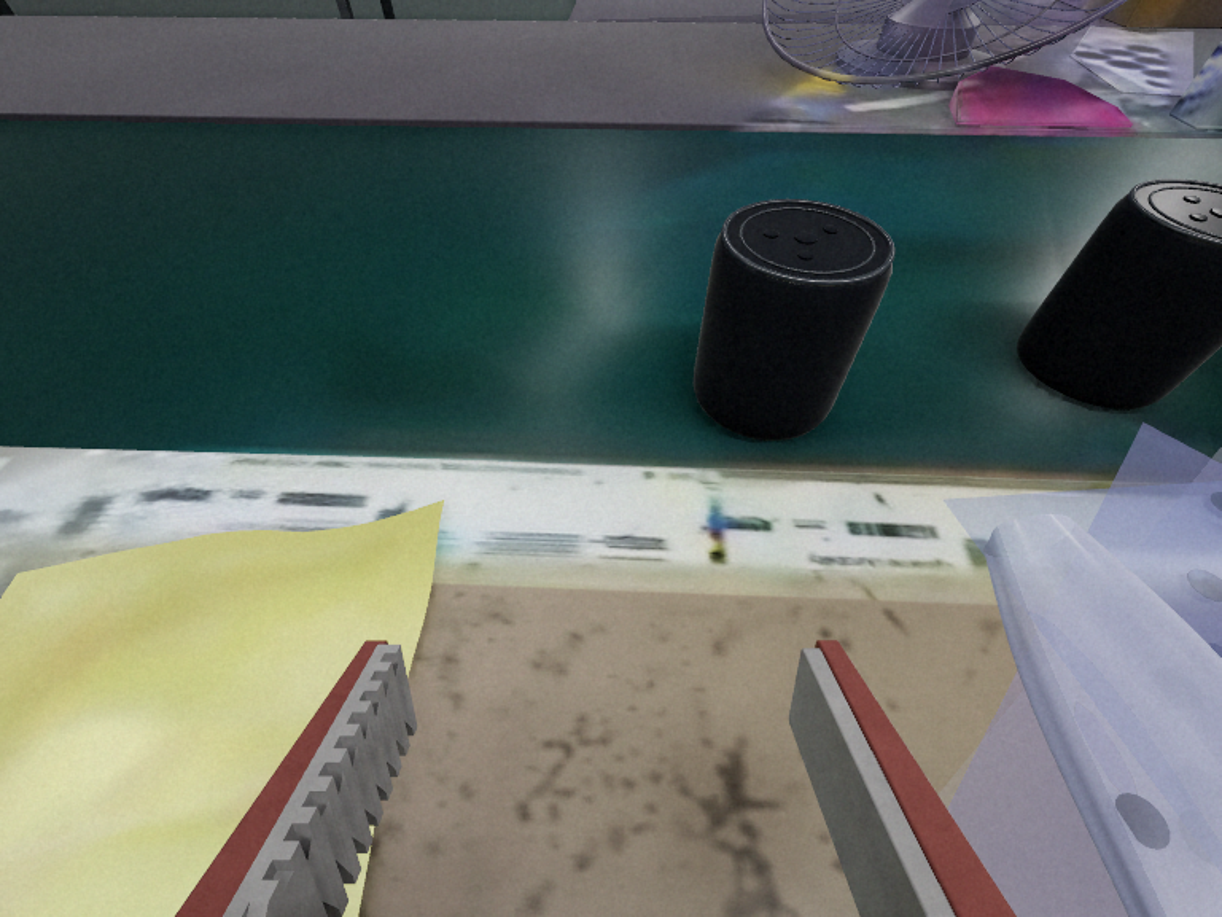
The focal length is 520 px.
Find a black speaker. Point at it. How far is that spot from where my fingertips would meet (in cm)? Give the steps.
Where the fingertips would meet: pixel (602, 684), depth ≈ 9.5 cm
Black speaker: pixel (834, 280), depth ≈ 18.3 cm
Forward = object depth - fingertip depth = 18.3 - 9.5 = 8.8 cm
Right of the fingertips ≈ 8.1 cm
Down from the fingertips ≈ -10.4 cm
Straight-line distance = √(forward² + right² + down²) = √(8.8² + 8.1² + (-10.4)²) = 15.8 cm
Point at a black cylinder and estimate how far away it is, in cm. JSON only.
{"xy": [1124, 292], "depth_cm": 22.9}
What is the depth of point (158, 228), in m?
0.385
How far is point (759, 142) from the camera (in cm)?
49.3
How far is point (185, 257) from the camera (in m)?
0.358
